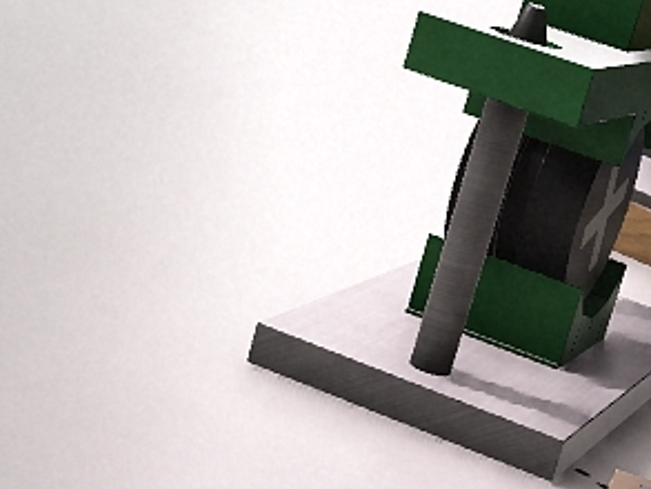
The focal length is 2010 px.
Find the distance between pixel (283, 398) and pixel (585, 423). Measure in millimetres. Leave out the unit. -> 63
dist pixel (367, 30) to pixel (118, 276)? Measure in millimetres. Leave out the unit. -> 506
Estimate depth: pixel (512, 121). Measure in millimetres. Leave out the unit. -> 406
